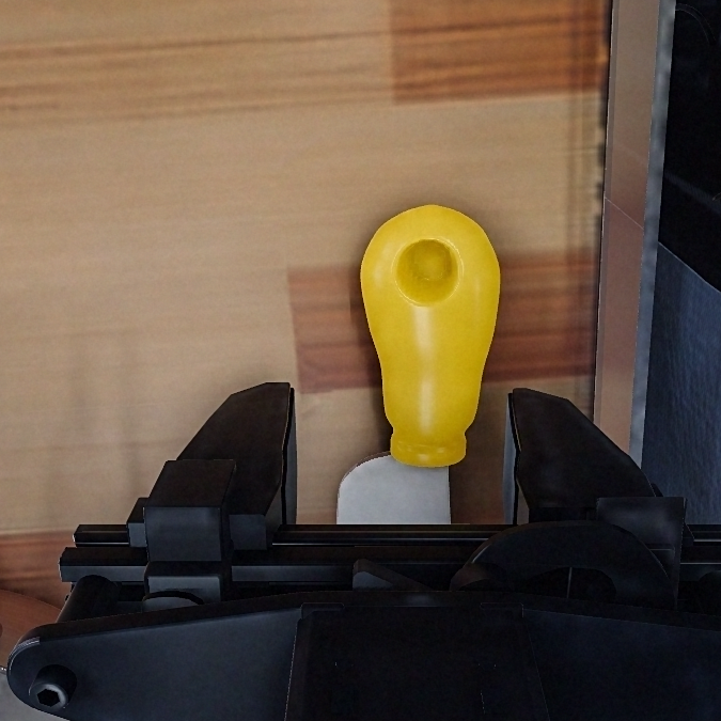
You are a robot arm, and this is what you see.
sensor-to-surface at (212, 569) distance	11.8 cm.
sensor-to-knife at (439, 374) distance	16.7 cm.
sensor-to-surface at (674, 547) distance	12.0 cm.
